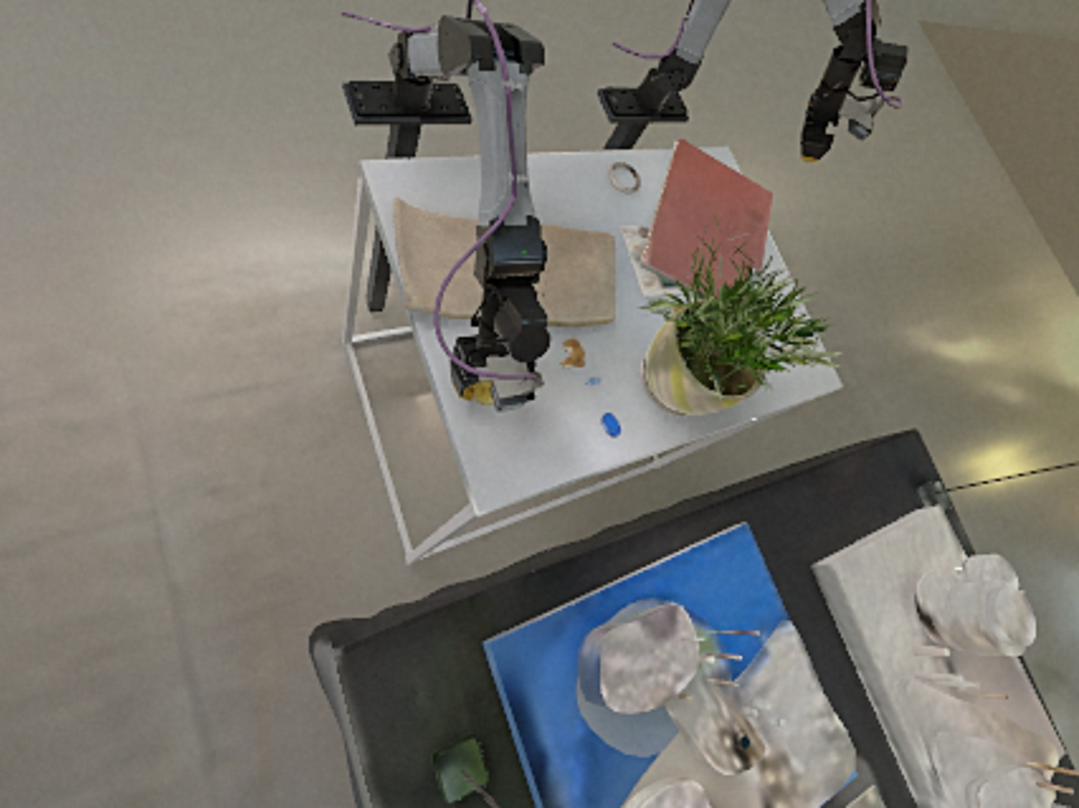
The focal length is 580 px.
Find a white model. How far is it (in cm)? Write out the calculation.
Location: (938, 606)
Edges: (877, 716), (1025, 650)
Apparent span = √((1025 - 877)² + (716 - 650)²) = 162 px
Actual span ≈ 26.6 cm
Depth = focal length × actual span / apparent span = 580 × 26.6 / 162 = 95.2 cm
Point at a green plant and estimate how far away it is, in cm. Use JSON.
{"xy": [680, 363], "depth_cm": 89.3}
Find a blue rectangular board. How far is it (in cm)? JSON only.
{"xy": [675, 753], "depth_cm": 82.8}
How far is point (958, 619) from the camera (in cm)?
99.7
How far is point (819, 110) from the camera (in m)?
1.15
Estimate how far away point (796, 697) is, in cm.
92.9
